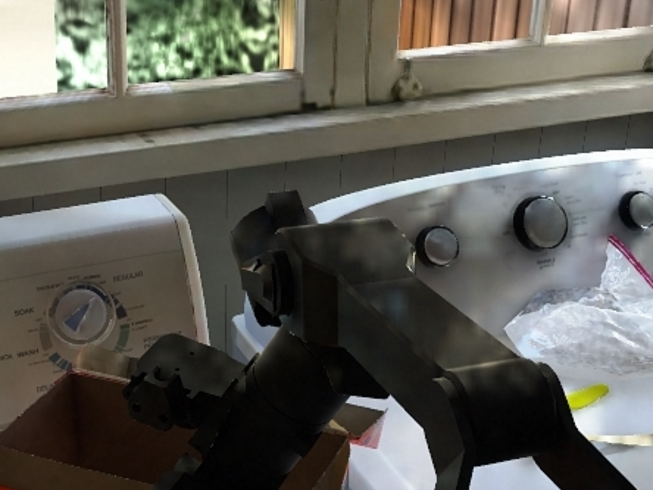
Tell me the distance from the camera to the control knob @ (539, 217).
A) 104 centimeters B) 210 centimeters C) 299 centimeters D) 147 centimeters
Answer: D
Tell me the distance from the camera to the washer dial @ (80, 312).
A) 266 centimeters B) 58 centimeters C) 124 centimeters D) 27 centimeters
Answer: C
Tell me the distance from the camera to the plastic zip bag @ (621, 320).
A) 263 centimeters B) 489 centimeters C) 142 centimeters
Answer: C
Tell me the distance from the camera to point (490, 459).
A) 182 centimeters B) 24 centimeters C) 93 centimeters D) 47 centimeters
Answer: D
